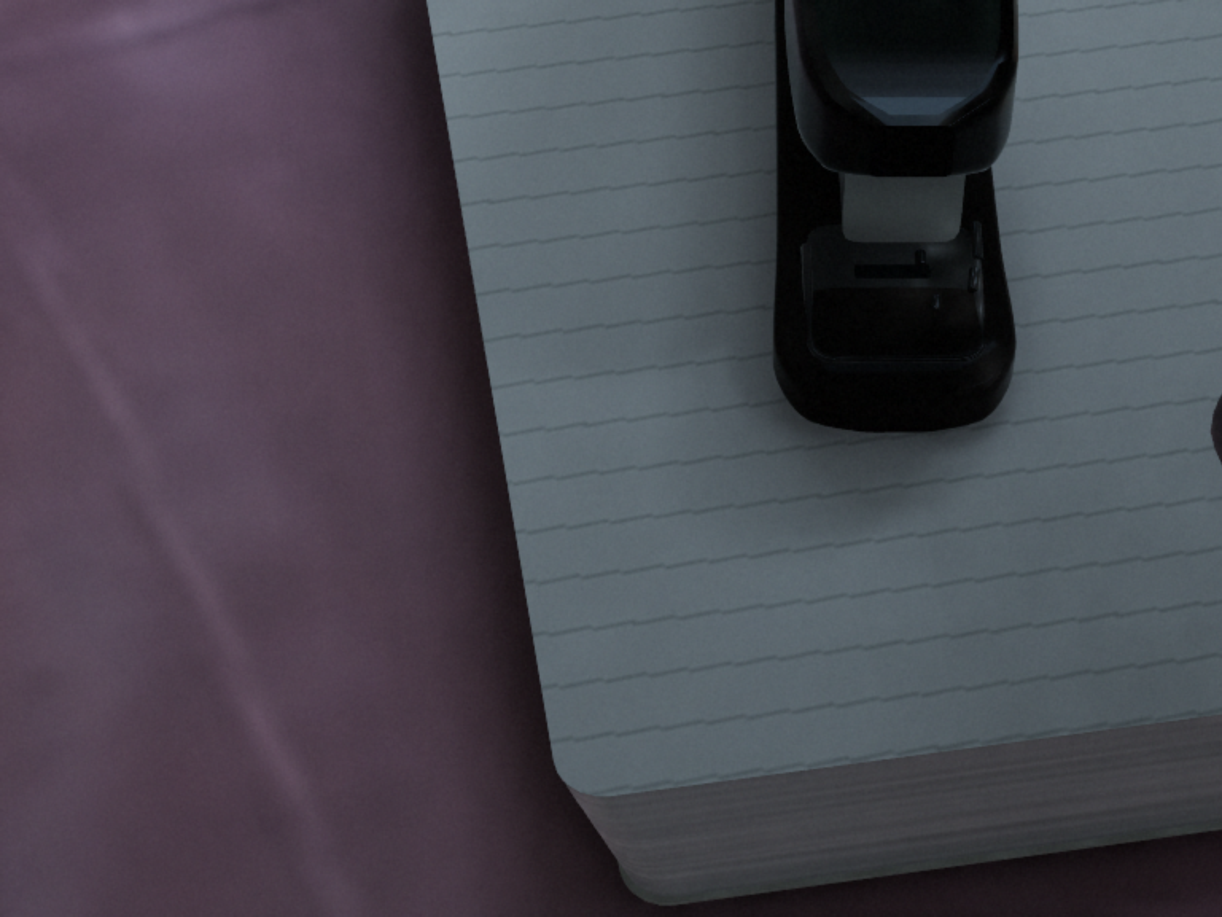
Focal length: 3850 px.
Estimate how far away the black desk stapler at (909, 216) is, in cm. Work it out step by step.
Physical size ~ 2.9 cm
Edge pixels: (776, 216), (997, 216)
Size in pixels = 997 - 776 = 221 px
Depth = focal length * physical size / size in pixels = 3850 * 2.9 / 221 = 50.5 cm
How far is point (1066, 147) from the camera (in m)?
0.528
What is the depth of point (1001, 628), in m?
0.477
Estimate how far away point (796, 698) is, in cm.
46.9
